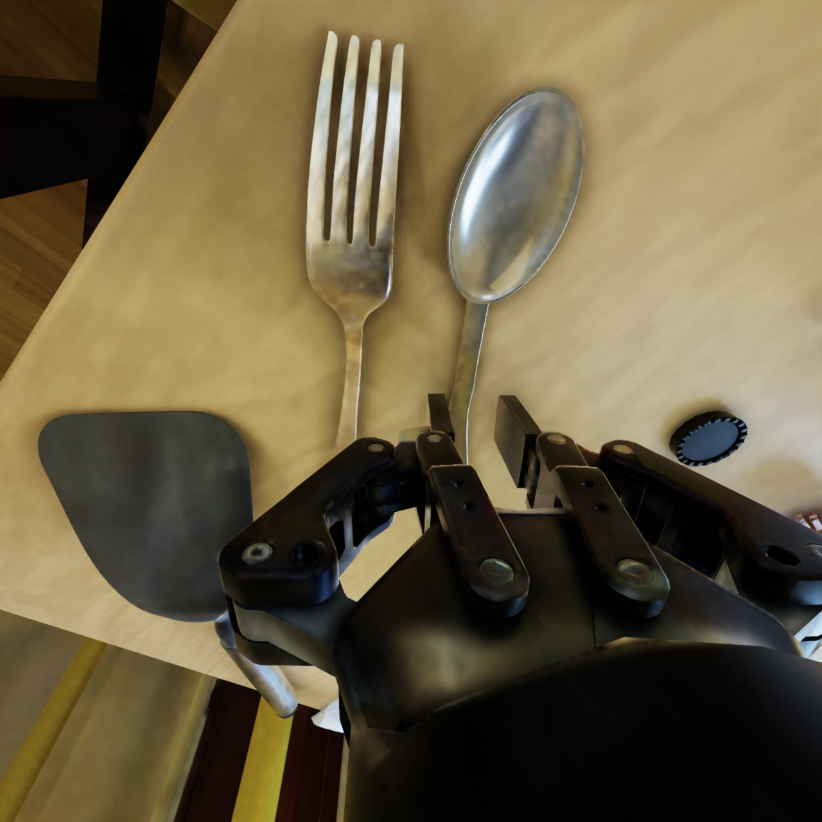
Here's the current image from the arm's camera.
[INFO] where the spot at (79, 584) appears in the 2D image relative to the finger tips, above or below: Below.
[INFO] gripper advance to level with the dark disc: 8mm.
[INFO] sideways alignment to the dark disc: Right by 109mm.
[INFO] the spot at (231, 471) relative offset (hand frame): Left by 109mm / down by 30mm / forward by 6mm.
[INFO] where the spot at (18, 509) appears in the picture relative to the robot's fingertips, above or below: Below.
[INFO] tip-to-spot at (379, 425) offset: Left by 40mm / down by 11mm / forward by 14mm.
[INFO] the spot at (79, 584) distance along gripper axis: 43mm.
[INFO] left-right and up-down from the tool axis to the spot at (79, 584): Left by 243mm / down by 141mm.
